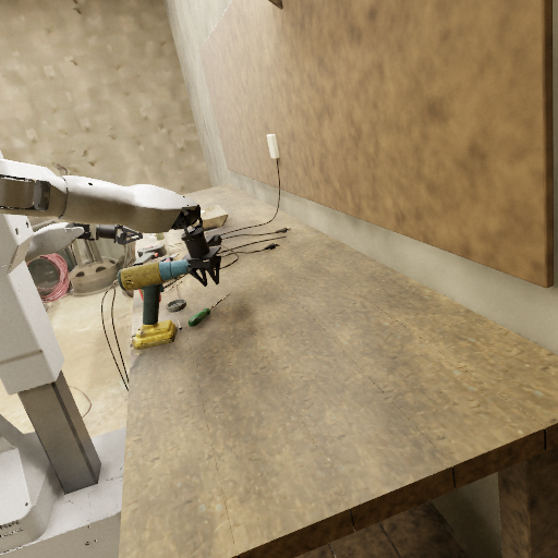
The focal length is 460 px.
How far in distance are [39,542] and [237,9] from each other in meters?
2.25

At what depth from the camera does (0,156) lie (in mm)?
1437

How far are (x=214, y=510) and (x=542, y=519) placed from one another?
2.011ft

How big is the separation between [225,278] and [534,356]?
998 mm

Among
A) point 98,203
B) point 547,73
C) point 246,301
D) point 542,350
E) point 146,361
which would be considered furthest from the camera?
point 246,301

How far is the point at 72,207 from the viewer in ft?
3.30

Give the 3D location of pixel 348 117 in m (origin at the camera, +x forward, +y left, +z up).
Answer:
(1.325, -0.198, 0.463)

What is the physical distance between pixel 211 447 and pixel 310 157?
1237 mm

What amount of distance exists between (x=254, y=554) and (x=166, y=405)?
15.70 inches

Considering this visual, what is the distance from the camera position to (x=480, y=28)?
758mm

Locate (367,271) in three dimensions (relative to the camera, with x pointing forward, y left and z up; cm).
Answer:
(135.6, -26.0, 2.1)

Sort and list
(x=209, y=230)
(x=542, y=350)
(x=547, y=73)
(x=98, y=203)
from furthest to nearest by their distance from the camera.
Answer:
1. (x=209, y=230)
2. (x=98, y=203)
3. (x=542, y=350)
4. (x=547, y=73)

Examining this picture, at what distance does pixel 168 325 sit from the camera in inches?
46.94

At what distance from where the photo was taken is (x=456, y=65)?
837mm

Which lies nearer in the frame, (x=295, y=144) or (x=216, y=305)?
(x=216, y=305)

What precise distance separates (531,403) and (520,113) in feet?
1.48

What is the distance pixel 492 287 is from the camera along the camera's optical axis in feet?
3.12

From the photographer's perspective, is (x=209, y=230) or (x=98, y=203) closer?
(x=98, y=203)

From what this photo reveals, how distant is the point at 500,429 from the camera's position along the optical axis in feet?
2.20

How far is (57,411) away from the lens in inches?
62.52

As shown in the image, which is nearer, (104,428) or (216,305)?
(216,305)

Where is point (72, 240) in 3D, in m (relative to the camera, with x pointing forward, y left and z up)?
(1.693, 0.755, 0.141)

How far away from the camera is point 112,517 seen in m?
1.54
